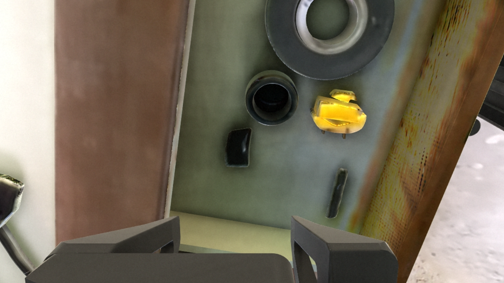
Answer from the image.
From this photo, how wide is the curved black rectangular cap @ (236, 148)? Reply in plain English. It's about 17 millimetres across.
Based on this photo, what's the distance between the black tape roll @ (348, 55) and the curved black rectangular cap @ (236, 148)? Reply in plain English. Just about 99 millimetres.
